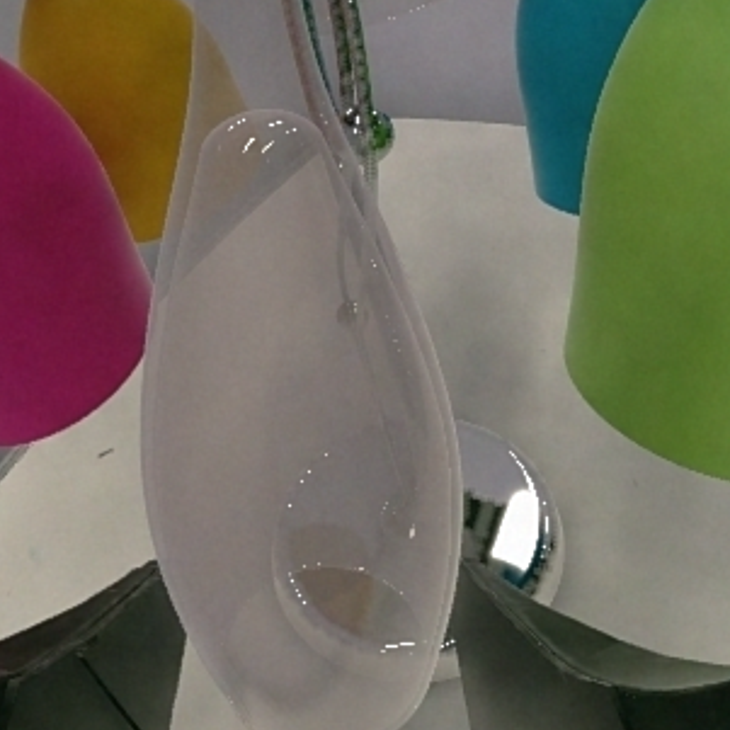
**Question:** Would you say the clear champagne flute at (321, 520) sits under 6 inches away from the camera?
A: No
B: Yes
**Answer:** B

**Question:** What is the depth value of point (634, 238)?
A: 4.1 inches
B: 2.7 inches
**Answer:** A

**Question:** Checking: how far is point (503, 340) from my camera right now?
A: 16.3 inches
B: 11.4 inches
**Answer:** A

**Question:** Is point (537, 292) nearer to the point the photo was taken from than point (706, 556)?
A: No
B: Yes
**Answer:** A

**Question:** Say whether point (166, 685) sits closer to the lens than point (648, 605) does.
A: No
B: Yes
**Answer:** B

**Question:** camera to point (566, 306) distance pls
A: 31.0 inches
B: 17.1 inches
**Answer:** B

